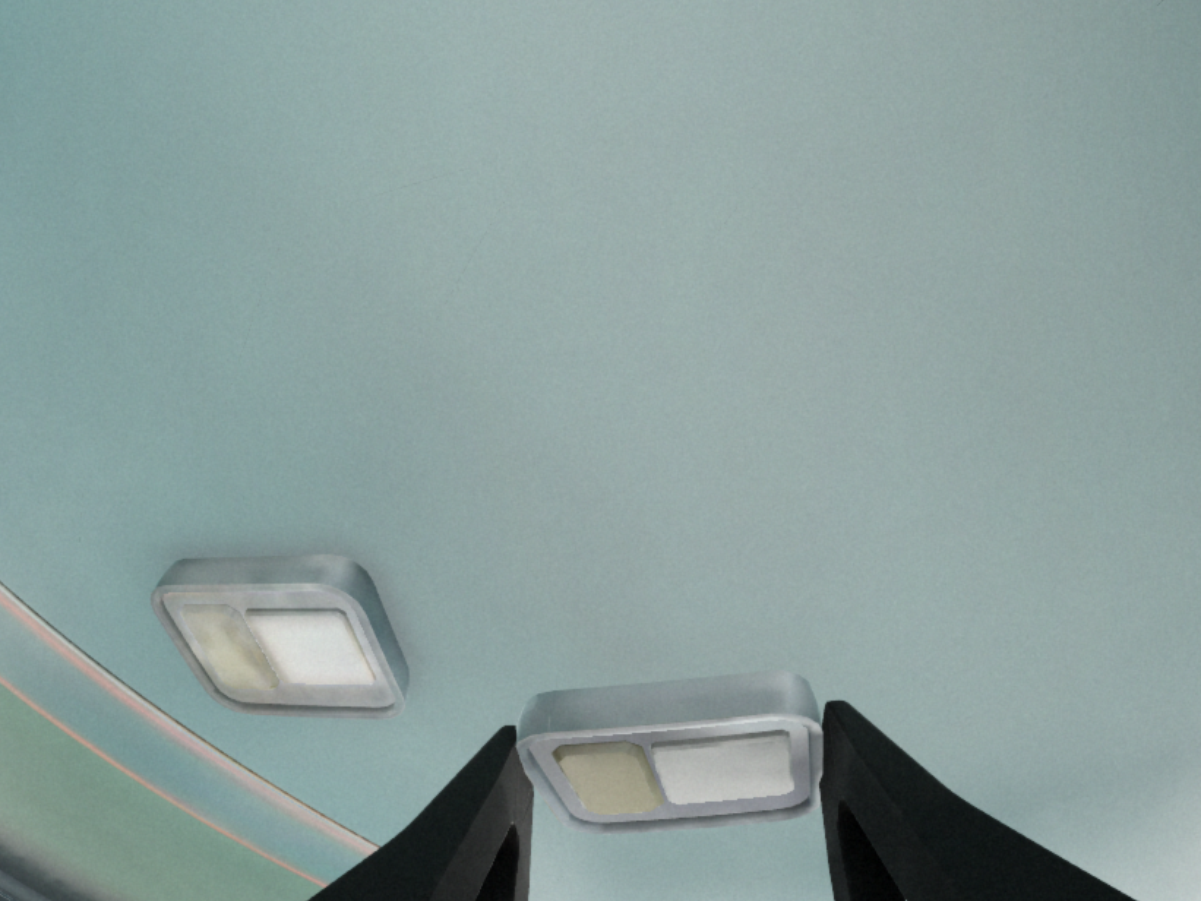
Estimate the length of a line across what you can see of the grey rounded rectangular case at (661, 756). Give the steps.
Real span ≈ 4.4 cm
Edges: (523, 769), (823, 741)
Span in pixels = sqrt((823 - 523)^2 + (769 - 741)^2) = 301 px
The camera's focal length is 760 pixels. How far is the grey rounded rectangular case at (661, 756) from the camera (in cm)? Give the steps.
Depth = focal length * real span / span in pixels = 760 * 4.4 / 301 = 11.1 cm
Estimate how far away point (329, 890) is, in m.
0.06
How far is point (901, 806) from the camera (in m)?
0.07
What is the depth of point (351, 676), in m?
0.12
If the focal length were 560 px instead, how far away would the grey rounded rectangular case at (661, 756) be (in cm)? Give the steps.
Depth = focal length * real span / span in pixels = 560 * 4.4 / 301 = 8.2 cm
